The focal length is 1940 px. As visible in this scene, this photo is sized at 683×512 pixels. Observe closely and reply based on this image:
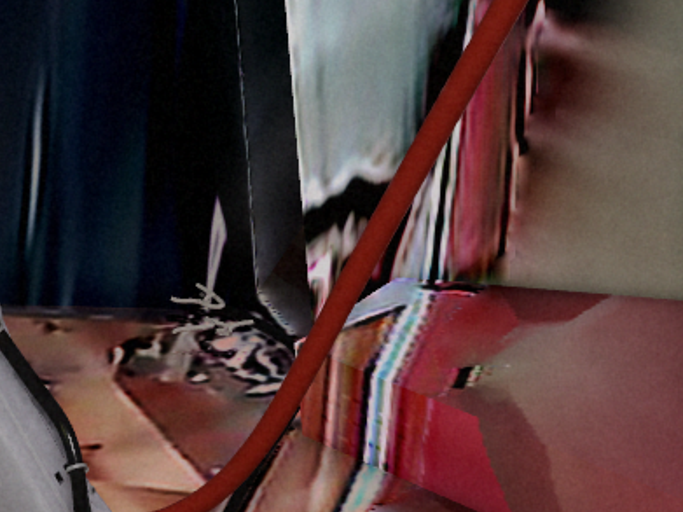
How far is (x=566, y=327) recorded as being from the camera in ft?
5.211

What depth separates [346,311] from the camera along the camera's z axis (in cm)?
129.0

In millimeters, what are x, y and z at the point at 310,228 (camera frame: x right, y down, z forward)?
(-27, -24, 1682)

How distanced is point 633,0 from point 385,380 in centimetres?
35.6

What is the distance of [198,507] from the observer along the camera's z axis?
56.03 inches

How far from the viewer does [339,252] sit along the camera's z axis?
168.5cm

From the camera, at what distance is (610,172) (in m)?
1.575

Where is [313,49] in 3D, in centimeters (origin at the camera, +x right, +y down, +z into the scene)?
(-2.3, -17.0, 159.7)

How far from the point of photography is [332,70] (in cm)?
160.1

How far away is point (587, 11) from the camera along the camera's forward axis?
151.3 centimetres

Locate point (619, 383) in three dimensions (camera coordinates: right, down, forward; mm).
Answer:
(217, 100, 1510)

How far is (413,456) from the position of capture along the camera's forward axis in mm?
1553

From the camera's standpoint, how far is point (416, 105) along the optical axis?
5.234ft
